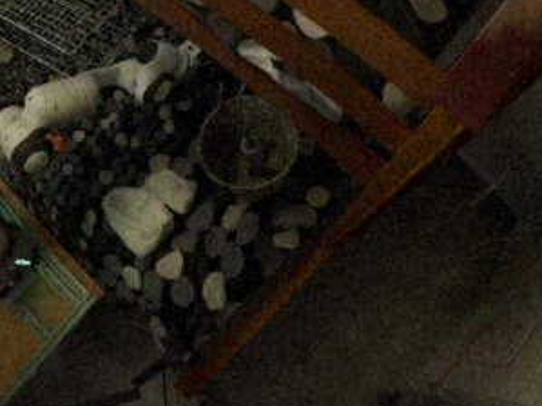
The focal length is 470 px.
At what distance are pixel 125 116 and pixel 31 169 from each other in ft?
2.053

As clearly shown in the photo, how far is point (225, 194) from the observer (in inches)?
59.36

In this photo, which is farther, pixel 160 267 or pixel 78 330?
pixel 78 330

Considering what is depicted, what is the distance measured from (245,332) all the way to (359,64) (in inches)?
32.87

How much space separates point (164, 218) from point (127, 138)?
0.376m

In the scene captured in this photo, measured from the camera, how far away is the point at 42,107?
0.964 m

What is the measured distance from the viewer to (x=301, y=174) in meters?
1.514

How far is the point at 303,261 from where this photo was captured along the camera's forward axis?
4.361 feet

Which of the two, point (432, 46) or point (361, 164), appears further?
point (361, 164)

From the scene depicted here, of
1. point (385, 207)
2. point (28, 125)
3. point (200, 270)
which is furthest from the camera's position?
point (385, 207)

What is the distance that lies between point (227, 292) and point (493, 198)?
1.711 metres

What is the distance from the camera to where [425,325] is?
2.204 m

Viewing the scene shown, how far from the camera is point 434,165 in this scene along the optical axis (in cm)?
123.2

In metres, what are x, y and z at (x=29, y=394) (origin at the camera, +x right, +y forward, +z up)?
(-1.184, 1.996, -0.958)

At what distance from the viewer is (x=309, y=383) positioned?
2.106 meters

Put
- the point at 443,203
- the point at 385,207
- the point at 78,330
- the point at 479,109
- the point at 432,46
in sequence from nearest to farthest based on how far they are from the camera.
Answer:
the point at 479,109 < the point at 432,46 < the point at 385,207 < the point at 78,330 < the point at 443,203

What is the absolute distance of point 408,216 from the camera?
91.89 inches

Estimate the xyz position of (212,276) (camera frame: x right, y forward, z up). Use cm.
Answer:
(-17.5, 141.2, -22.3)

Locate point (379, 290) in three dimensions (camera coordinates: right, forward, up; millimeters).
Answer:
(535, 2233, -419)

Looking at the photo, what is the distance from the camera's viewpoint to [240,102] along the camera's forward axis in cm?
133.5

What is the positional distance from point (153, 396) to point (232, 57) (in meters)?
1.746

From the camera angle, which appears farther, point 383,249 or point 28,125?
point 383,249

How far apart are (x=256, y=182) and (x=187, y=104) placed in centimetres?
36.7
